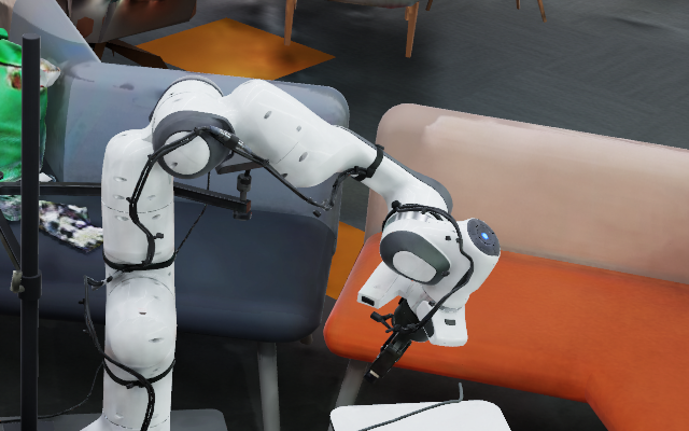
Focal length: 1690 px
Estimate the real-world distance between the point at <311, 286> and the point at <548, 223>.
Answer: 0.7 m
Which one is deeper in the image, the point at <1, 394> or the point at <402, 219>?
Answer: the point at <1, 394>
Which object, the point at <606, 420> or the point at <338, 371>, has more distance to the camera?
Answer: the point at <338, 371>
